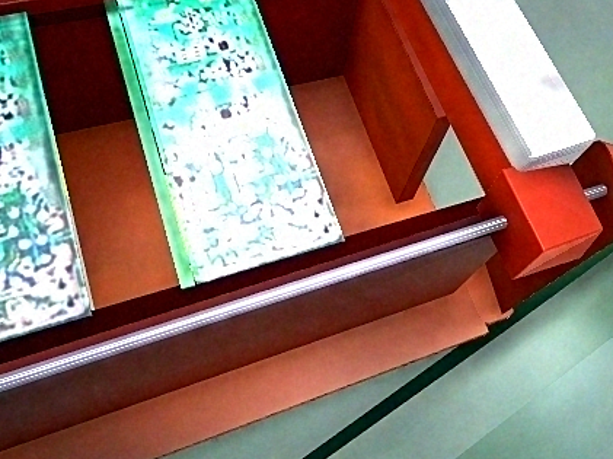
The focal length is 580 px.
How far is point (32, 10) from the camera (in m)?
0.285
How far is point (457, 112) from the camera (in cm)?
26.6
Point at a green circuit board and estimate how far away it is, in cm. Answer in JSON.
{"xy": [222, 190], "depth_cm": 26.7}
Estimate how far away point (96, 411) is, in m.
0.304
